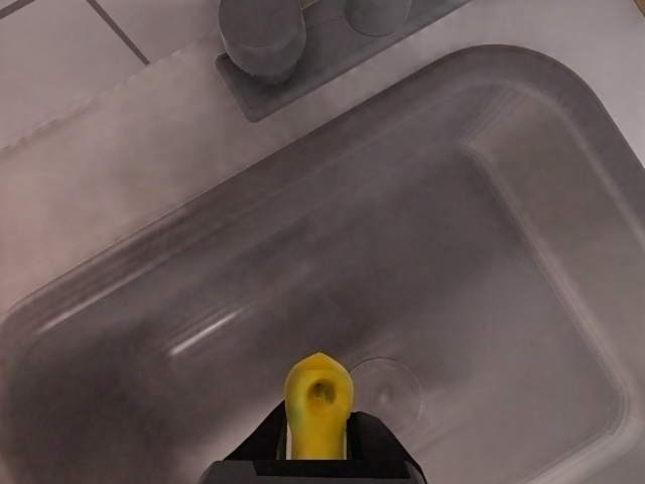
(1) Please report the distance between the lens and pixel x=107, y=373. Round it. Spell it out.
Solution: fourteen centimetres
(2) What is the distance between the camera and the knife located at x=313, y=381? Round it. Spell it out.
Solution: nine centimetres
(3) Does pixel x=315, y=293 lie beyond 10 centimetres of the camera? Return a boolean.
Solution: true
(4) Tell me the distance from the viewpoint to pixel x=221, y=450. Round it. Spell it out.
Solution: fourteen centimetres
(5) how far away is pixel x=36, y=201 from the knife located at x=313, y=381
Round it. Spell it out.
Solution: eleven centimetres
